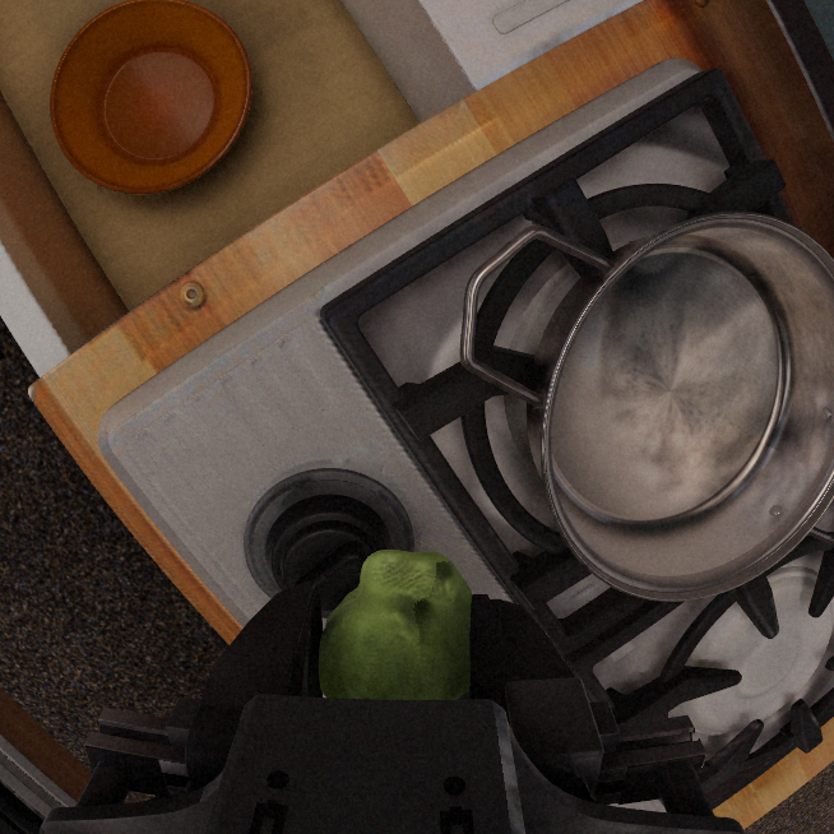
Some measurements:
- the orange round container located at (165,68) target offset from the jaw tips: 4.0 in to the left; 5.7 in up; 6.0 in forward
- the silver metal pot located at (649,390) offset from fingertips: 2.6 in to the right; 1.4 in up; 2.1 in forward
